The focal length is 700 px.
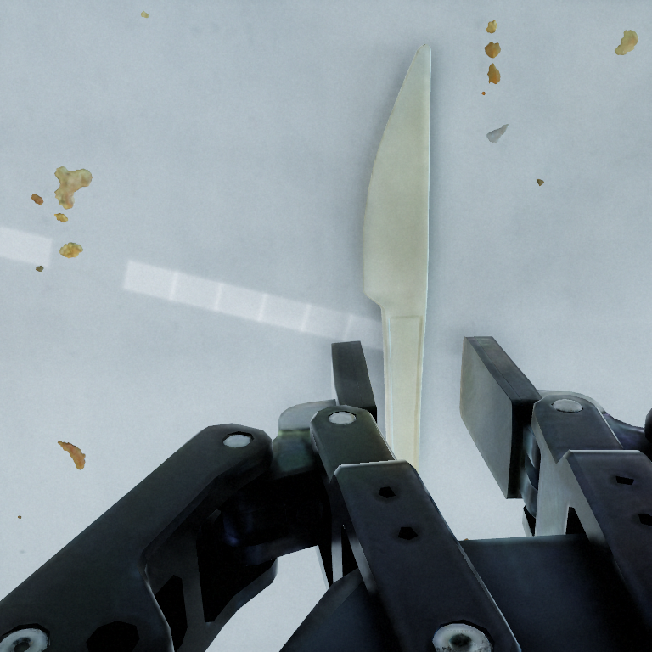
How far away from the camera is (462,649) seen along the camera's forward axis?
6.9 cm

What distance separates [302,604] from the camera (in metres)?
0.218

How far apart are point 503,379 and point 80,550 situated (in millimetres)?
88

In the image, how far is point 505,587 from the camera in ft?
0.287

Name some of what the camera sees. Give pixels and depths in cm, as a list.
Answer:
- cream utensil (394, 256): 17.8 cm

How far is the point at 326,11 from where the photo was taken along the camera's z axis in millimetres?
160

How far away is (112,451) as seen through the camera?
7.72 inches

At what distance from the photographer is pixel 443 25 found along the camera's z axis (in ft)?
0.533

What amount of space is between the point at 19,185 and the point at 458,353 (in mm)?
119

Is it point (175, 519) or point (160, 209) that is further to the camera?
point (160, 209)

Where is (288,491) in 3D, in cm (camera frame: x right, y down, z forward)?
(-0.6, 2.8, 11.8)

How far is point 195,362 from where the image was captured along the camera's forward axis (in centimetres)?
18.8

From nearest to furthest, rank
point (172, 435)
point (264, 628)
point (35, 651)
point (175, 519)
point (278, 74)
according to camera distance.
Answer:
point (35, 651)
point (175, 519)
point (278, 74)
point (172, 435)
point (264, 628)

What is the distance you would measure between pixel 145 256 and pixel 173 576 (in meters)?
0.096

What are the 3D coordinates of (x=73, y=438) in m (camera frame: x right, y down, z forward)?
(-0.070, 0.031, 0.194)

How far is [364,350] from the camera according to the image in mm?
190

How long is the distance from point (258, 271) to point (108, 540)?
0.319 feet

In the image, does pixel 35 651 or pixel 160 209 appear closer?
pixel 35 651
